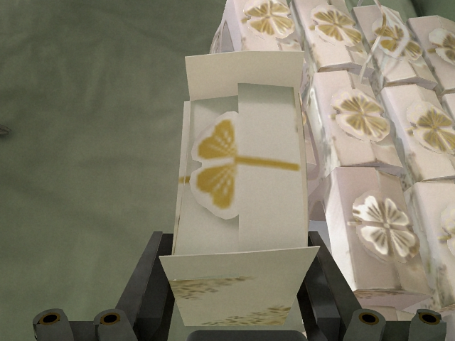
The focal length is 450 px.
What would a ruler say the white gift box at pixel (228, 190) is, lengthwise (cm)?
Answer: 13.0
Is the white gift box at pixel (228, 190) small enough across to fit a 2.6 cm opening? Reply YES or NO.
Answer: NO
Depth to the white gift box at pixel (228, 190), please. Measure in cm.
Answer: 17.4
